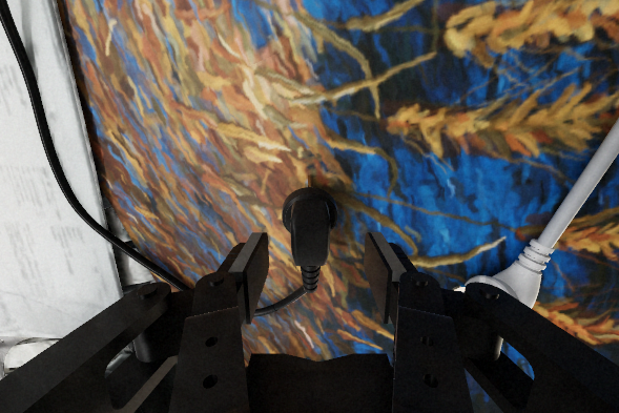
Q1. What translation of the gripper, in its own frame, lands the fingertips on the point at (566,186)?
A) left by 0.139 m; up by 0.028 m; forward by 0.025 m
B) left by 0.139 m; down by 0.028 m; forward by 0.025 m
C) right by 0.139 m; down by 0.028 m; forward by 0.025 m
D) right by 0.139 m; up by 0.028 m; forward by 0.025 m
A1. D

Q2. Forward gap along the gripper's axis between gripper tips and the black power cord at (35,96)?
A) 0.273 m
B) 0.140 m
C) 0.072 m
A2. C

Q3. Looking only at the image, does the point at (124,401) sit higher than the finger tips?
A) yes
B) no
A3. B

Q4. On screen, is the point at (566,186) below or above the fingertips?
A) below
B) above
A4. B

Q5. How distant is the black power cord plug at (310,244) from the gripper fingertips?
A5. 0.009 m

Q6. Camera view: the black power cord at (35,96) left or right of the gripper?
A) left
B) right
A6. A

